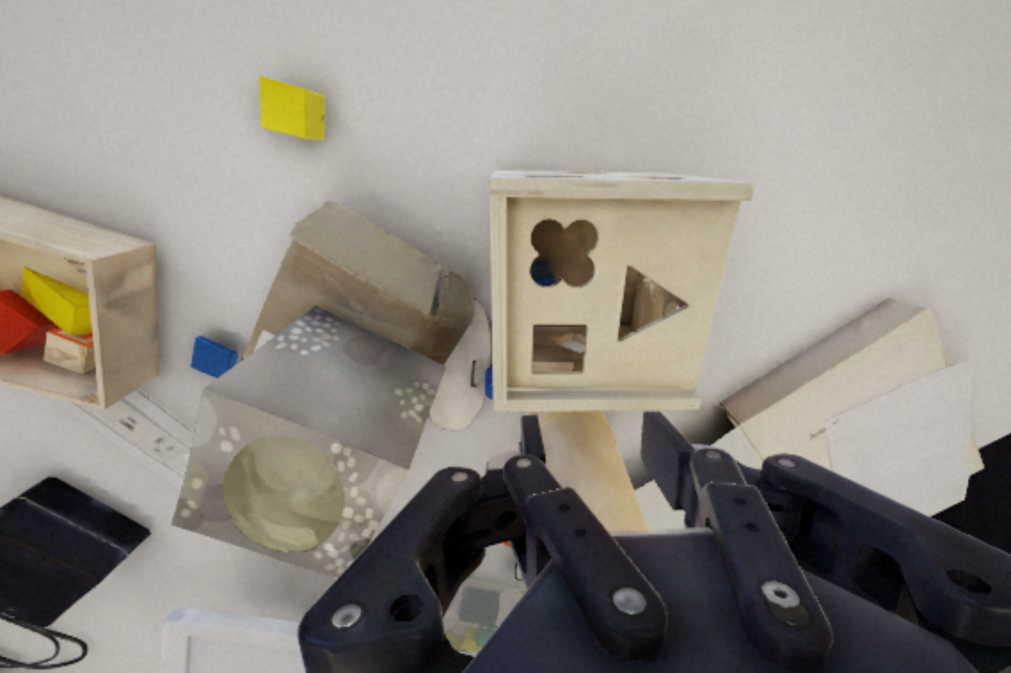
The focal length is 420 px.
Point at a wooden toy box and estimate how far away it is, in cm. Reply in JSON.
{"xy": [620, 293], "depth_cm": 25.2}
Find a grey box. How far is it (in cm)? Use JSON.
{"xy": [329, 414], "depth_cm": 23.8}
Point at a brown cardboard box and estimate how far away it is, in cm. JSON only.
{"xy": [391, 286], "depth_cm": 32.0}
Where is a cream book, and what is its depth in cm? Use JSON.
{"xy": [846, 363], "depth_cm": 38.3}
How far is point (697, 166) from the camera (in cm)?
34.0
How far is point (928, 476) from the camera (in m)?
0.455
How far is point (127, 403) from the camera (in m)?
0.412
